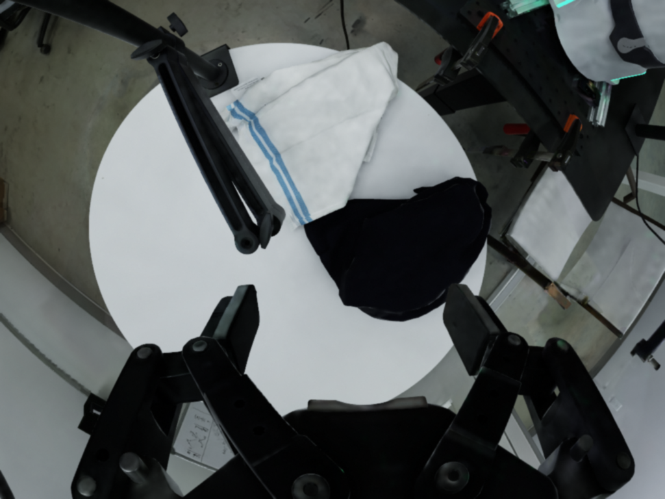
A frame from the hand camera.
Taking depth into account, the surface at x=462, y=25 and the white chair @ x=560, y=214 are 88 centimetres apart.
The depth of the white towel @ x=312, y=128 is 44 centimetres.
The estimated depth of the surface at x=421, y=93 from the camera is 80 centimetres.
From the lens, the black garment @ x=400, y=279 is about 49 centimetres away.
